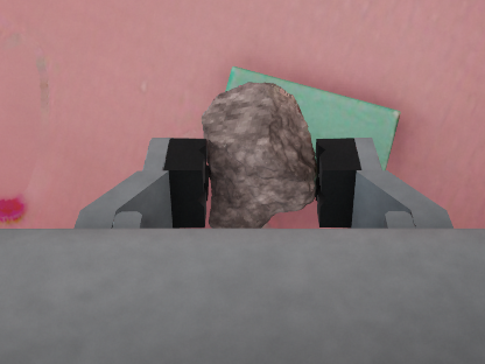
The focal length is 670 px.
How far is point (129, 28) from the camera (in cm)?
25.8
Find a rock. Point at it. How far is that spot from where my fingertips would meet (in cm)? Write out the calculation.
Where the fingertips would meet: pixel (261, 156), depth ≈ 18.1 cm
Rock: pixel (251, 160), depth ≈ 16.9 cm
Ahead = object depth - fingertip depth = 16.9 - 18.1 = -1.2 cm
Right of the fingertips ≈ -0.3 cm
Down from the fingertips ≈ 0.0 cm
Straight-line distance = sqrt(ahead^2 + right^2 + down^2) = sqrt((-1.2)^2 + (-0.3)^2 + 0.0^2) = 1.2 cm
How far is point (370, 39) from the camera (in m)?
0.251
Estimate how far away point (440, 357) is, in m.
0.102
